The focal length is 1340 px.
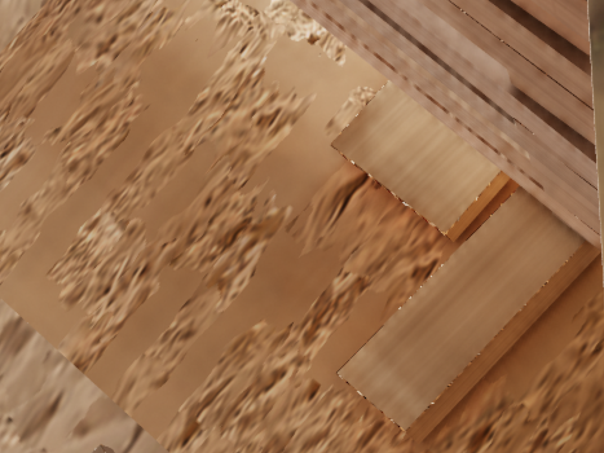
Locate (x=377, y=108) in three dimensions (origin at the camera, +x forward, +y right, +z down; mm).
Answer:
(1306, 73, -115)

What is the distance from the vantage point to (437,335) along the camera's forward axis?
3.883 ft

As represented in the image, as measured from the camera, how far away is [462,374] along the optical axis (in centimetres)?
117.2

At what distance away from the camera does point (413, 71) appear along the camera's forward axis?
114.6 cm

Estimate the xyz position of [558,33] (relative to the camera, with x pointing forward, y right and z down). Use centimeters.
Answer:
(77.7, 14.9, -11.2)

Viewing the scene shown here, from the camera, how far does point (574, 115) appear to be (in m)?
0.869

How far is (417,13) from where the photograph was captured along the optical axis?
3.212 feet

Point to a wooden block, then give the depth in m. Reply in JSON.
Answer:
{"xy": [418, 372], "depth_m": 1.178}

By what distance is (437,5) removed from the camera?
91.2cm

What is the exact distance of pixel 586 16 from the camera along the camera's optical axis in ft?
2.324

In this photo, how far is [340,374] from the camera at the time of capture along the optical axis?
1198 mm
